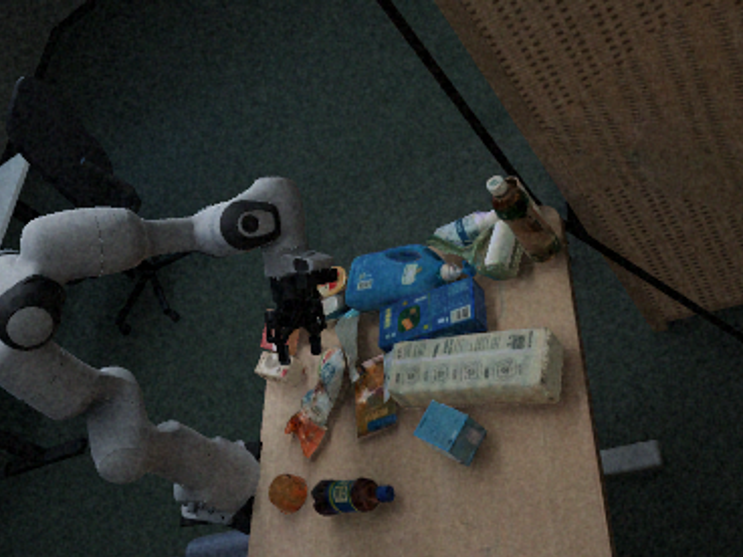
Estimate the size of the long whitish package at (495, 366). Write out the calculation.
Real size ~ 34.1 cm
Edges: (383, 371), (562, 364)
Size in pixels = sqrt((562 - 383)**2 + (371 - 364)**2) = 179 px
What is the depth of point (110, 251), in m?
1.18
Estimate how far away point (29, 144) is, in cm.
280.5
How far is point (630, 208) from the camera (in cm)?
160.2
